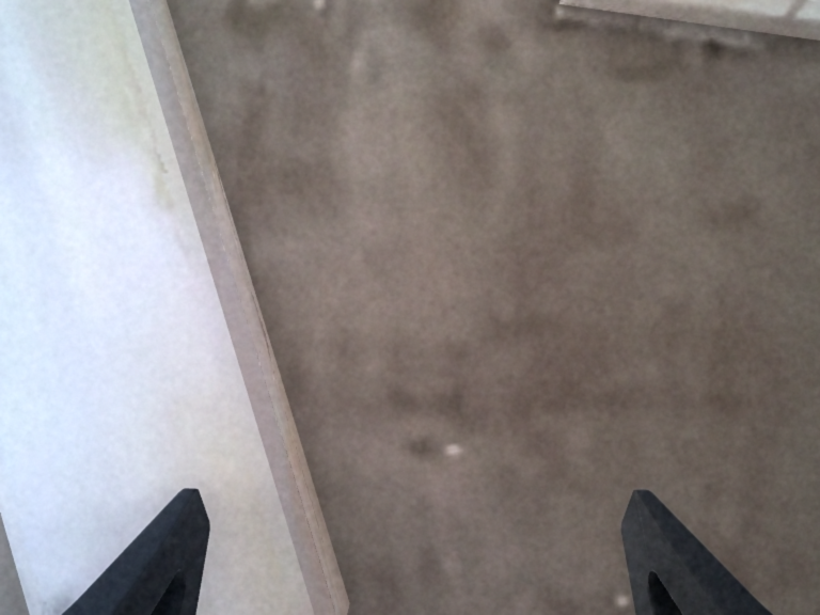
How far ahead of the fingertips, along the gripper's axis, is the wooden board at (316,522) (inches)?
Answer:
1.5 in.
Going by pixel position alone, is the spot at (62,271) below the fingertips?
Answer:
No.
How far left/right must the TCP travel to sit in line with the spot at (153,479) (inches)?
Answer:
2.9 in left.
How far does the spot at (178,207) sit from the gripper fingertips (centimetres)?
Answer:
10.6 cm.
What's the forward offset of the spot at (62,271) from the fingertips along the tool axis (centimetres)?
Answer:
6.5 cm.
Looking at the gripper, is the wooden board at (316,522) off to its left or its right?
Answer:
Left.
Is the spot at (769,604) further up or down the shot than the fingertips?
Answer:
Down.
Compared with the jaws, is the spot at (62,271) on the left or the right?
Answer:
Left.
